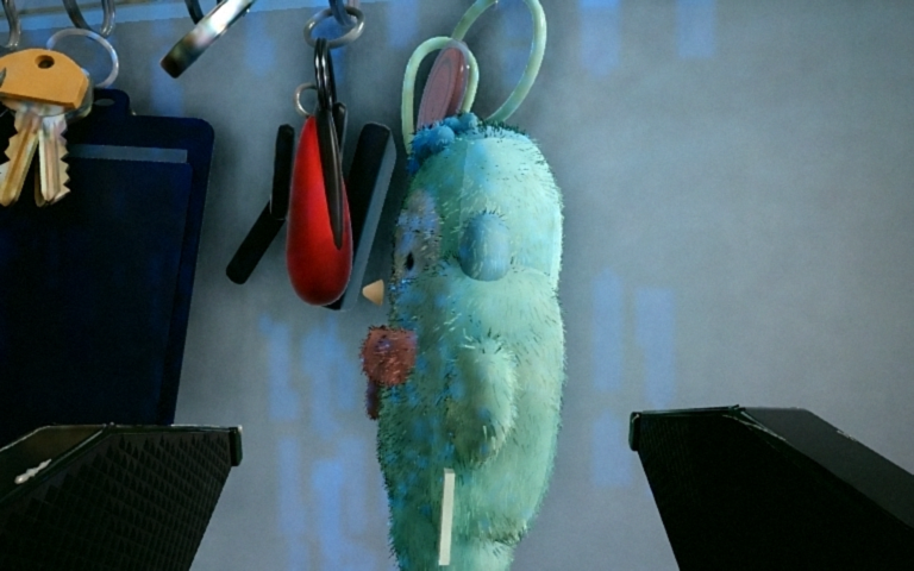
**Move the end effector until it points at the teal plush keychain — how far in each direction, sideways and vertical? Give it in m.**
right by 0.007 metres and up by 0.017 metres

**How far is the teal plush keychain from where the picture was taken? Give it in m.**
about 0.104 metres

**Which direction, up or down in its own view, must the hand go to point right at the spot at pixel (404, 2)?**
up

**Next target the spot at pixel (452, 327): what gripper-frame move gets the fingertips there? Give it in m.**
right by 0.002 metres, up by 0.011 metres and forward by 0.019 metres

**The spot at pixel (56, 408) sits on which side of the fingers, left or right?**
left

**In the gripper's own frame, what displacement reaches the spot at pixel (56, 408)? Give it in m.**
left by 0.114 metres, down by 0.028 metres and forward by 0.074 metres

